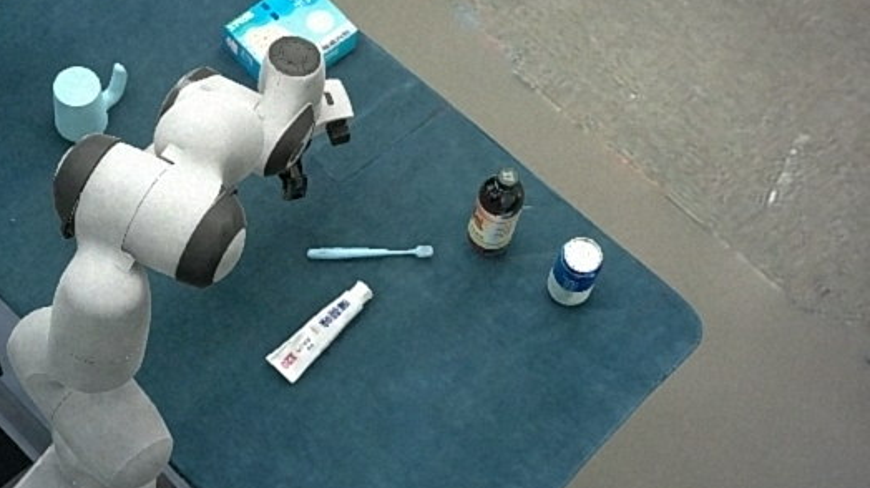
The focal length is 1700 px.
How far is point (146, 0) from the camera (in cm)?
273.1
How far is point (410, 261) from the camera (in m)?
2.541
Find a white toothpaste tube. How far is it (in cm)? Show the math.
Pixel: (314, 332)
Opposite edges: (279, 370), (354, 295)
Size in pixels = sqrt((354 - 279)^2 + (370 - 295)^2) = 106 px
Real size: about 15.5 cm
Distance from the camera = focal length * real size / size in pixels = 1700 * 15.5 / 106 = 248.6 cm
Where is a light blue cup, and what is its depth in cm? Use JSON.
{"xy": [72, 83], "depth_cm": 253.3}
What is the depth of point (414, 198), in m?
2.592
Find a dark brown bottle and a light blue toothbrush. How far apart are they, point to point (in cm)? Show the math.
Dark brown bottle: pixel (502, 221), depth: about 244.8 cm
Light blue toothbrush: pixel (362, 253), depth: about 253.2 cm
Difference across the image: about 20.6 cm
Depth difference = 253.2 - 244.8 = 8.4 cm
Total distance = sqrt(difference across the image^2 + depth difference^2) = sqrt(20.6^2 + 8.4^2) = 22.2 cm
